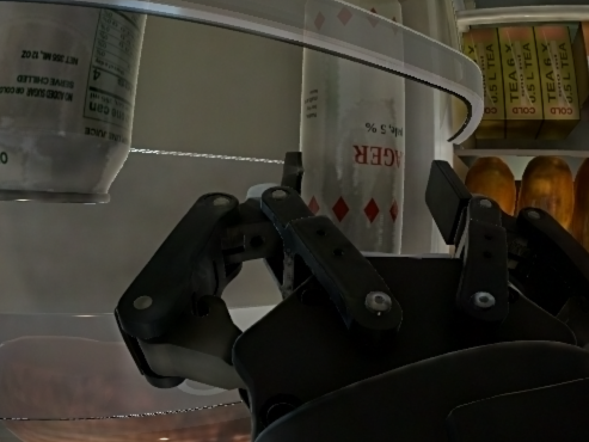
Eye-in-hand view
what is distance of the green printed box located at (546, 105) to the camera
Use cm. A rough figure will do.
40cm
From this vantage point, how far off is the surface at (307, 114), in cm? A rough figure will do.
18cm
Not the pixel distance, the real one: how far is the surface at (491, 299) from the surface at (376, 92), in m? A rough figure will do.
0.12m
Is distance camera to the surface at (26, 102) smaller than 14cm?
Yes
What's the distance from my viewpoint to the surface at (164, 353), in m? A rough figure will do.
0.08m
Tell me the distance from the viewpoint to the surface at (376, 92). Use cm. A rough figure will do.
17cm
